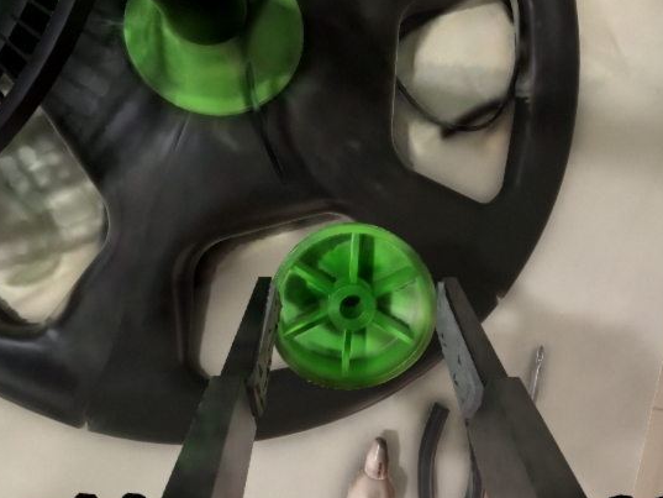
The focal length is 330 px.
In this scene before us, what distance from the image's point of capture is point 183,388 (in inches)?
8.85

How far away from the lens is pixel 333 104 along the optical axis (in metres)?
0.194

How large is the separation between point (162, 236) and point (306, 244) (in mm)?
126

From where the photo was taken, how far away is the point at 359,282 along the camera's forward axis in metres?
0.118

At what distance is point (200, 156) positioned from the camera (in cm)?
18.8

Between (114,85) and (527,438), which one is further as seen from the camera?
(114,85)

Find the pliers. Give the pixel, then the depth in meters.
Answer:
[427,471], 0.256 meters

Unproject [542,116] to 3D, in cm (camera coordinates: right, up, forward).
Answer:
(15.3, 9.6, 23.4)

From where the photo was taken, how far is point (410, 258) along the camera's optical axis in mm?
112

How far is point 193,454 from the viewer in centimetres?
6.8

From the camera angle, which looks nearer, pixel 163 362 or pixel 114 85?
pixel 114 85

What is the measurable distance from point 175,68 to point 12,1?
83mm

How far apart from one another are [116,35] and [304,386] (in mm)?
235

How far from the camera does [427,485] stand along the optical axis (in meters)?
0.257

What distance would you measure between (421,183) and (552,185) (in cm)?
10.4

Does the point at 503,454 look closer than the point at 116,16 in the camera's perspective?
Yes

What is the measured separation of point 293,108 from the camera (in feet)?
0.620

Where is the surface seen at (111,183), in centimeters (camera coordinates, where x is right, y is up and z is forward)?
(-12.4, 3.7, 19.0)

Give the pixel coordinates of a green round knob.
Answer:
(346, 328)
